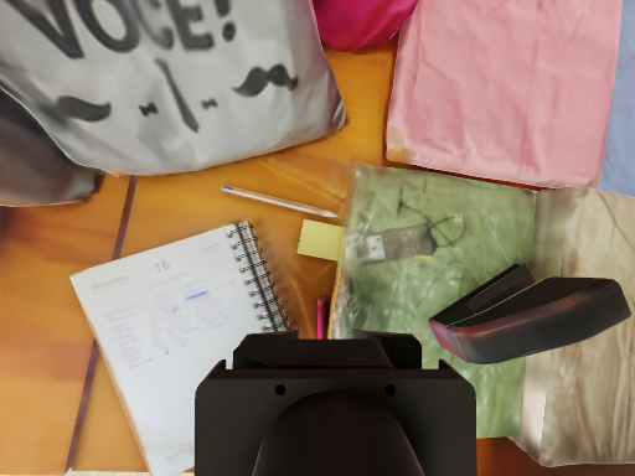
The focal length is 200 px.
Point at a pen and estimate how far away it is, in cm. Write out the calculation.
Pixel: (282, 202)
Edges: (221, 187), (339, 216)
Apparent size = sqrt((339 - 221)^2 + (216 - 187)^2) = 122 px
True size ≈ 12.7 cm
Distance = focal length * true size / apparent size = 200 * 12.7 / 122 = 20.8 cm
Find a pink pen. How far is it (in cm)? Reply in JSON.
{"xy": [321, 305], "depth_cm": 21.7}
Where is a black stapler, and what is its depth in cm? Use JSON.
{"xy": [488, 332], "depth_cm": 17.3}
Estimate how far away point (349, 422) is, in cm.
6.1
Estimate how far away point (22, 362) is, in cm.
18.4
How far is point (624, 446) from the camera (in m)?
0.24
